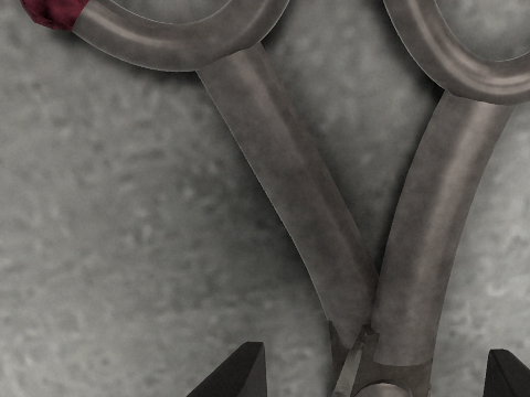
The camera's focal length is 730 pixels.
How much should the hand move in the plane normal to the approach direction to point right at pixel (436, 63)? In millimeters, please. 8 millimeters right / 48 millimeters up
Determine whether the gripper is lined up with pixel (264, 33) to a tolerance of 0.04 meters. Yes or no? No
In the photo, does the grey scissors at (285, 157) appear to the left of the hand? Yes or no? Yes
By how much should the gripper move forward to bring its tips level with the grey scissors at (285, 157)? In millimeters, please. Around 10 millimeters
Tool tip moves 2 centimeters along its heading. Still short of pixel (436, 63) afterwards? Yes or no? No
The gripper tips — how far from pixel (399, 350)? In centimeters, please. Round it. Around 1 centimeter
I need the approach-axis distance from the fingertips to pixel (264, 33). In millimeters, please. Around 10 millimeters
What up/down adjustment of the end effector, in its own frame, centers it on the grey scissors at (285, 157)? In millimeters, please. 34 millimeters up
